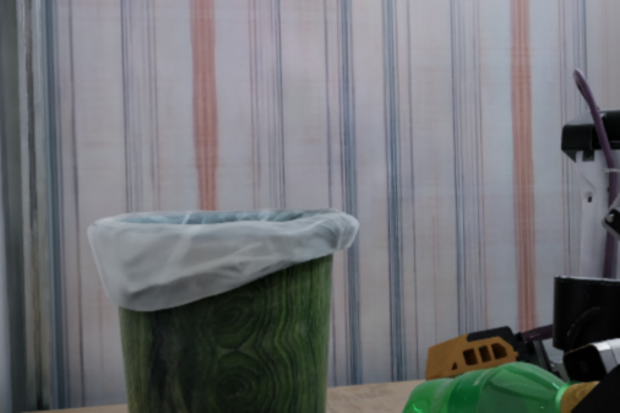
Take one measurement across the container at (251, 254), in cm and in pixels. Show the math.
Actual span ≈ 22.5 cm
Endpoints: (97, 264), (346, 248)
Span in the image = √((346 - 97)² + (264 - 248)²) = 250 px
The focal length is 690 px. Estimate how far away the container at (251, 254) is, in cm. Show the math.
Distance = focal length · actual span / span in the image = 690 · 22.5 / 250 = 62.1 cm
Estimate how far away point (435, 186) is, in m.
1.123
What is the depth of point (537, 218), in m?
1.153
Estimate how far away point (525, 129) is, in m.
1.149
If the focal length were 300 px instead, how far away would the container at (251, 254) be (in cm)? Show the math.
Distance = focal length · actual span / span in the image = 300 · 22.5 / 250 = 27.0 cm
